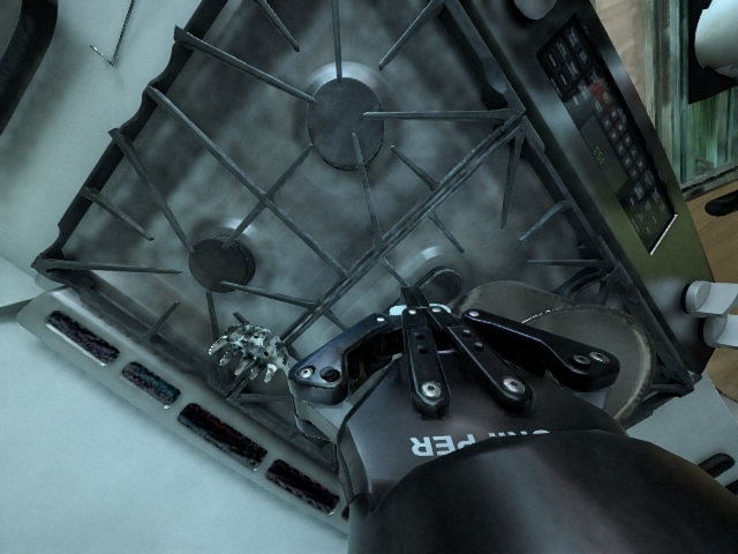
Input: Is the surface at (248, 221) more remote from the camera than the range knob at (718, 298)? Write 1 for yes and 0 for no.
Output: 0
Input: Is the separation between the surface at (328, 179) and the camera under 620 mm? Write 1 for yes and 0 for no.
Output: 1
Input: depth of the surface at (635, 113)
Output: 27.7 cm
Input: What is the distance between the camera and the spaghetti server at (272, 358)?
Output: 29.7 cm
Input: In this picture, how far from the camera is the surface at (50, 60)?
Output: 24.2 cm
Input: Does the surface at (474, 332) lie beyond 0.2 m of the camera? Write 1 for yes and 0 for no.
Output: 0
